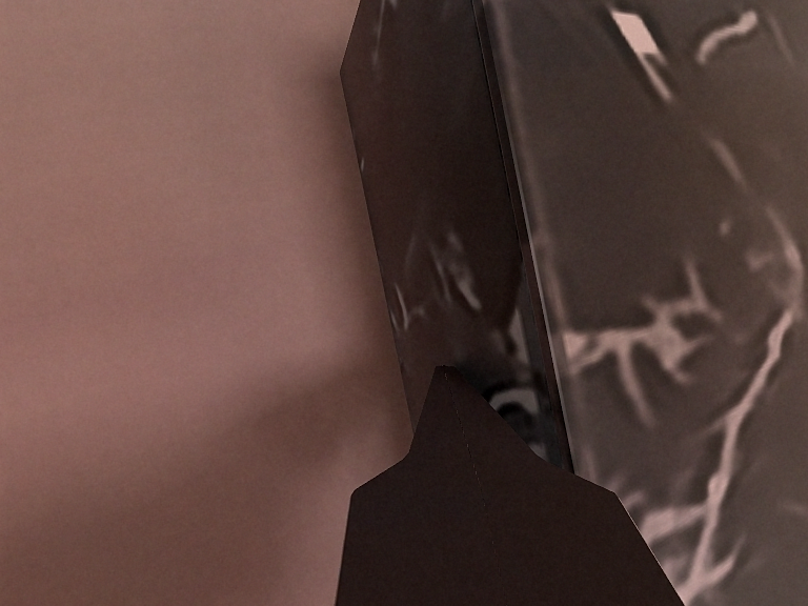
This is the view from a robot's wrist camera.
The point at (349, 71): still ahead of the fingertips after they advance 2 cm in the direction they face? Write 1 for yes and 0 for no. -> 1
Check whether the end effector's approach axis comes within 3 cm of the point at (415, 57). Write 1 for yes and 0 for no. -> 0
Should the jaws be shifted right to match up with the point at (770, 25)? Write 1 for yes and 0 for no. -> 1
Say the depth of the point at (415, 57). Measure in centimeters. -> Roughly 5.7 cm
Tell me the sideways offset of the point at (349, 71) relative to the end effector. Measure in centimeters. -> 2.0 cm to the left
